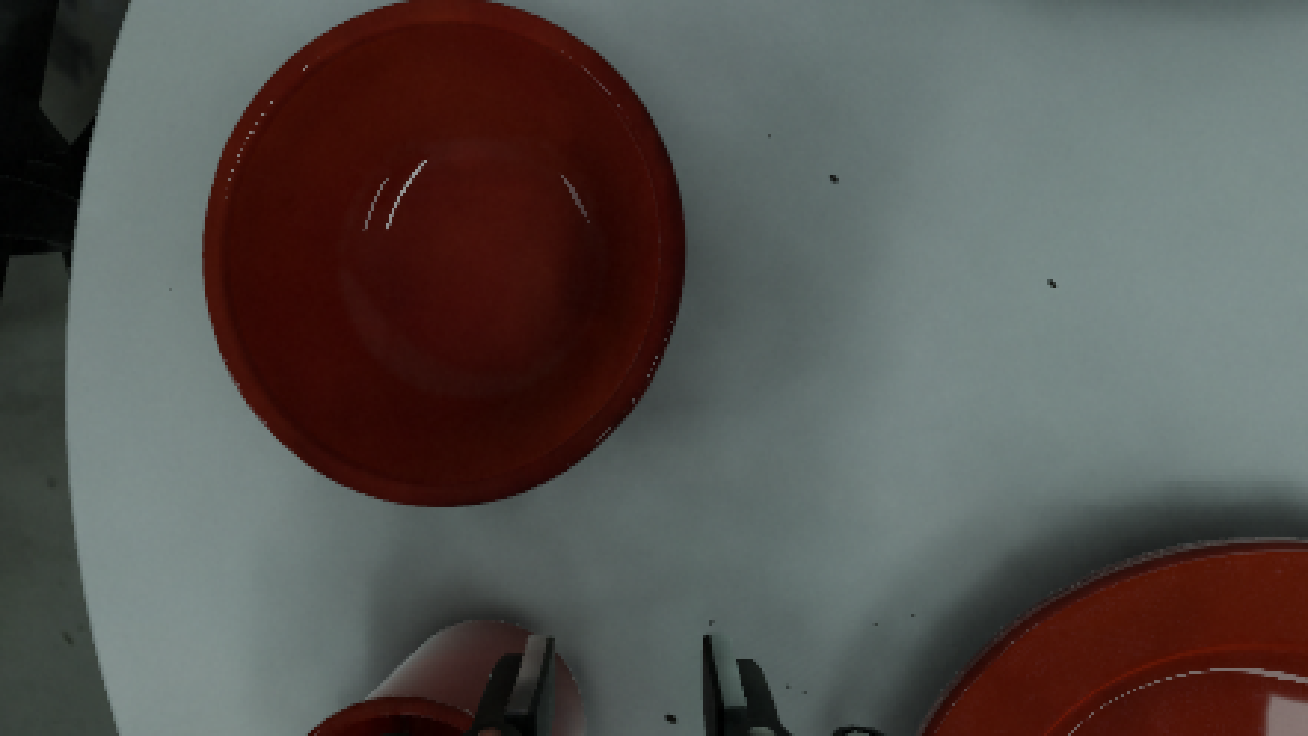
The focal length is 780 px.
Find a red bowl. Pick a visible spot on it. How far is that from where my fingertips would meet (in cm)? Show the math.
Where the fingertips would meet: pixel (629, 666), depth ≈ 19.9 cm
Red bowl: pixel (392, 316), depth ≈ 31.5 cm
Forward = object depth - fingertip depth = 31.5 - 19.9 = 11.6 cm
Right of the fingertips ≈ -9.6 cm
Down from the fingertips ≈ -8.9 cm
Distance = √(forward² + right² + down²) = √(11.6² + (-9.6)² + (-8.9)²) = 17.5 cm
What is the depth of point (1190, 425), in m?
0.282
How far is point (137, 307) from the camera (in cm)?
33.6
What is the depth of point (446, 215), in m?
0.314
